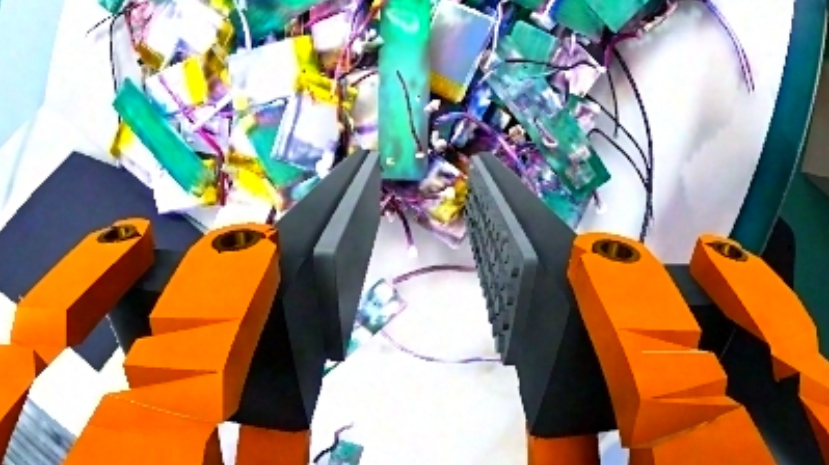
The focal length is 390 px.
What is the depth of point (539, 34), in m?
0.122
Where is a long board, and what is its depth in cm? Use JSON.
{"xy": [144, 119], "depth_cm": 13.7}
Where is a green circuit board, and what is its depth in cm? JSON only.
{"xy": [404, 55], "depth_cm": 12.3}
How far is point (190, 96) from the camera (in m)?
0.133
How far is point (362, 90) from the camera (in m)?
0.130
